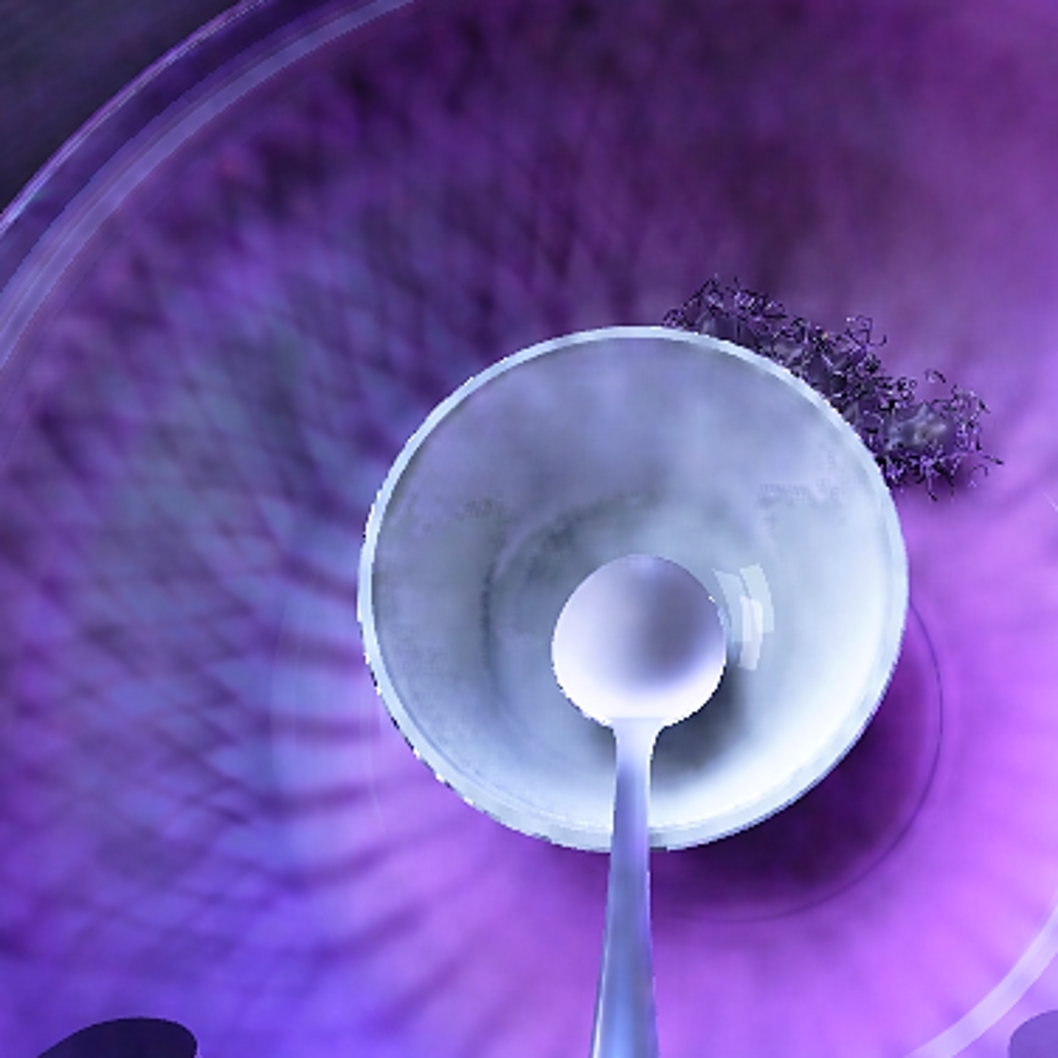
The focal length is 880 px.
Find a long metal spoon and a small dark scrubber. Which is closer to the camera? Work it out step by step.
Long metal spoon: pixel (668, 659), depth ≈ 18.9 cm
Small dark scrubber: pixel (932, 440), depth ≈ 20.9 cm
Depths: 18.9 < 20.9
Closer: long metal spoon
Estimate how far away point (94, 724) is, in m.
0.15
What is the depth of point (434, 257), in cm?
20.0
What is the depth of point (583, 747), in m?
0.19
